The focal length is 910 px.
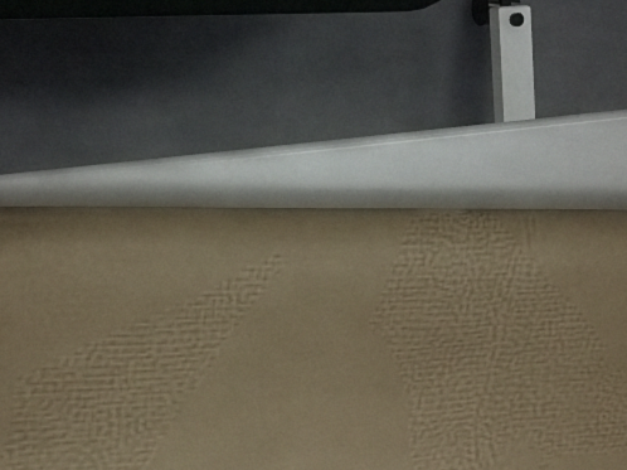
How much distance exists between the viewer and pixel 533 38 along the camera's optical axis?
1.128 metres

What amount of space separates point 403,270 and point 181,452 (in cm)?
7.3

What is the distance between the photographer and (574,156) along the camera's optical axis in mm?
258

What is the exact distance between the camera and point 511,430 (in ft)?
0.877

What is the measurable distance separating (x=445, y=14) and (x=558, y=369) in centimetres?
87.2

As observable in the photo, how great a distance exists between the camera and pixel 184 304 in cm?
22.3

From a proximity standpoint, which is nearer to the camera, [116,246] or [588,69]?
[116,246]

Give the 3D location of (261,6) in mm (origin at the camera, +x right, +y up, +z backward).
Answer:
(-39, 171, -679)

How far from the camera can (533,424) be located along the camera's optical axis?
10.59 inches

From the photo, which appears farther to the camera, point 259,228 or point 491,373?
point 491,373

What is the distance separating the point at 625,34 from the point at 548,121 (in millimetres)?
1002

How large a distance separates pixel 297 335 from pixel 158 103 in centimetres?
79.5

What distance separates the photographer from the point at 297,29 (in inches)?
40.37

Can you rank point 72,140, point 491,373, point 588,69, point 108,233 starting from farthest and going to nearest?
1. point 588,69
2. point 72,140
3. point 491,373
4. point 108,233

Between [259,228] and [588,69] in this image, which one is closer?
[259,228]

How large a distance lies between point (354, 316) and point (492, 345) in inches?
1.74

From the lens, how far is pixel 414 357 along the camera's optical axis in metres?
0.250

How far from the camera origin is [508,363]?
26.1cm

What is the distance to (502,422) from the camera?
10.46 inches

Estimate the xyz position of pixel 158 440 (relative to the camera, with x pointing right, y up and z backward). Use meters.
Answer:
(-0.039, -0.051, -0.232)

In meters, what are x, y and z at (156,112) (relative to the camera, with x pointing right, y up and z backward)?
(-0.172, 0.134, -0.996)

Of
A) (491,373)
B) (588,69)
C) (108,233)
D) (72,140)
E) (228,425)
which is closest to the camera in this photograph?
(108,233)

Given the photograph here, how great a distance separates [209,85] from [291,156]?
2.621ft
